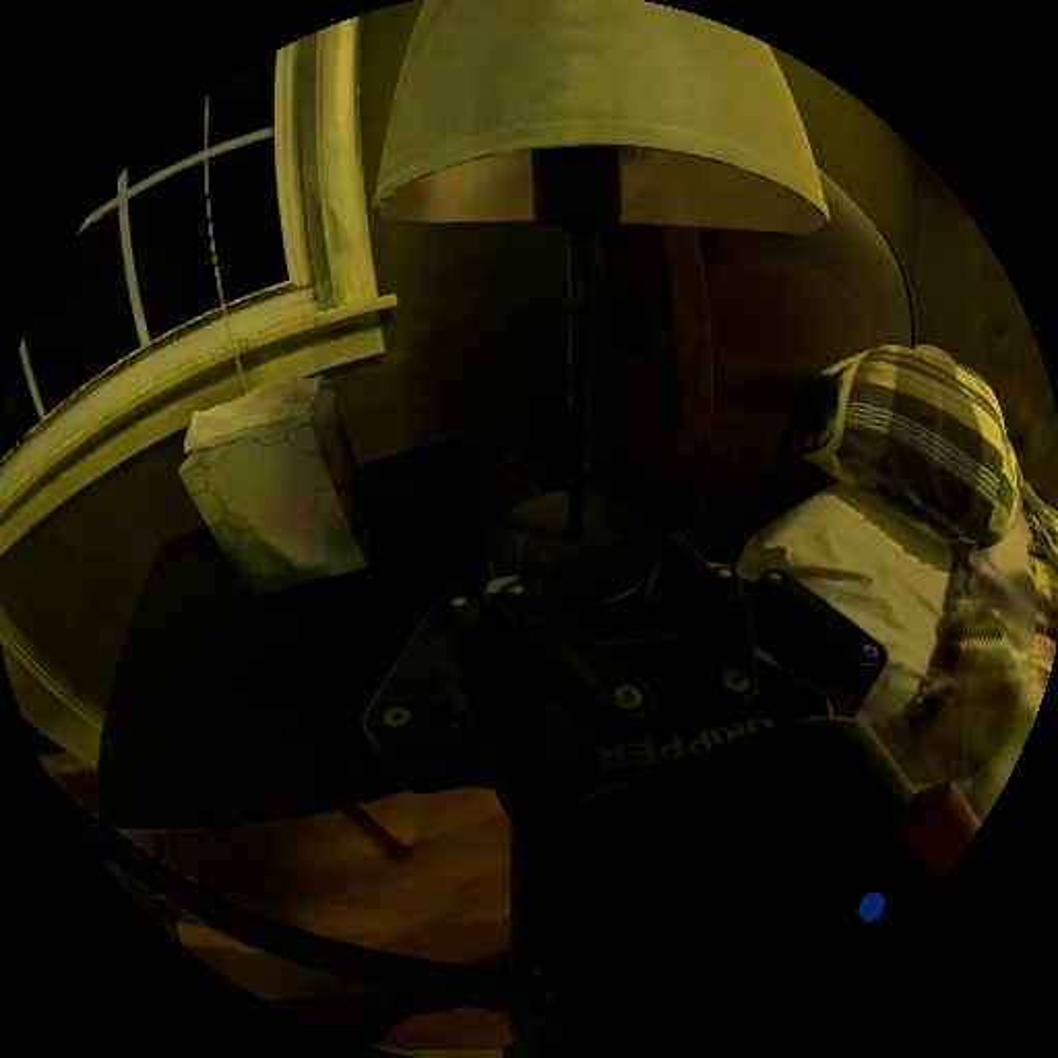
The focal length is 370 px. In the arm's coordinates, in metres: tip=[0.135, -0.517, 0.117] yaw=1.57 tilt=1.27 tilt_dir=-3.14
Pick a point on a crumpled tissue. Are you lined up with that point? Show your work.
Crumpled tissue: pixel (296, 389)
Going straight down, the gripper lands at: (588, 644)
Gap right in the picture ≈ -0.197 m
Gap up in the picture ≈ 0.116 m
Picture right, in the arm's axes = (cos(yaw), sin(yaw)) = (cos(1.57), sin(1.57)) = (0.001, 1.000)
Picture up, in the arm's axes = (-sin(yaw), cos(yaw)) = (-1.000, 0.001)
Move = gap right × picture right + gap up × picture up = -0.197 × (0.001, 1.000) + 0.116 × (-1.000, 0.001) = (-0.116, -0.197) m
Target = tip + move = (0.135, -0.517) + (-0.116, -0.197) = (0.019, -0.714) m
Distance to move = √((-0.116)² + (-0.197)²) = 0.229 m
Lined up (within 0.02 m)? 0.229 ≥ 0.02, so no
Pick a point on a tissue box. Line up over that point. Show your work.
Tissue box: pixel (284, 530)
Going straight down, the gripper lands at: (588, 644)
Gap right in the picture ≈ -0.211 m
Gap up in the picture ≈ 0.059 m
Picture right, in the arm's axes = (cos(yaw), sin(yaw)) = (cos(1.57), sin(1.57)) = (0.001, 1.000)
Picture up, in the arm's axes = (-sin(yaw), cos(yaw)) = (-1.000, 0.001)
Move = gap right × picture right + gap up × picture up = -0.211 × (0.001, 1.000) + 0.059 × (-1.000, 0.001) = (-0.059, -0.211) m
Target = tip + move = (0.135, -0.517) + (-0.059, -0.211) = (0.076, -0.728) m
Distance to move = √((-0.059)² + (-0.211)²) = 0.219 m
Lined up before moving (within 0.02 m)? 0.219 ≥ 0.02, so no
